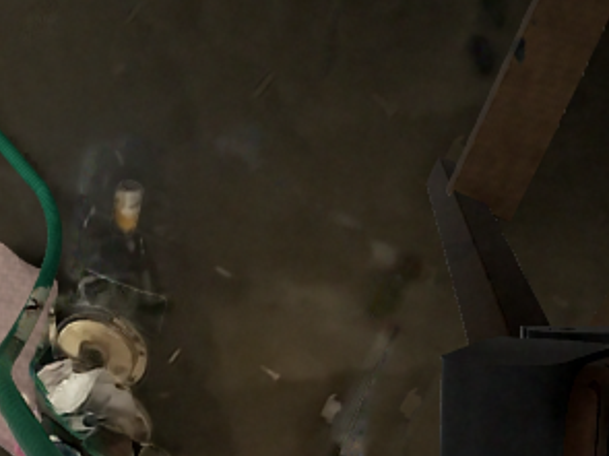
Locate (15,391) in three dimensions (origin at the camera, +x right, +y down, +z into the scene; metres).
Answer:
(-0.270, 0.139, 0.489)

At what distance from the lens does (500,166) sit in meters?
0.75

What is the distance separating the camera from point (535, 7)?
2.208ft

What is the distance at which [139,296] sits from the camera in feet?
3.58

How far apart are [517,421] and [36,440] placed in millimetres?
462

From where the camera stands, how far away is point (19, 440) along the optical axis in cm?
42.6

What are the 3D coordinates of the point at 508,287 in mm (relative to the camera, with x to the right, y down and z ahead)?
(183, 52, 509)

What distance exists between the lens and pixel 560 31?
677 mm

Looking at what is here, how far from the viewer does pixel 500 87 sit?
71.4 centimetres

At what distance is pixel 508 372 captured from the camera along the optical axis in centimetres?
4.3

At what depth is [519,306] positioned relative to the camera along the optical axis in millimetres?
477

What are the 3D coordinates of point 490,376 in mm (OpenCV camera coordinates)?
(14, 11, 43)

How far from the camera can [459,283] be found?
589 millimetres
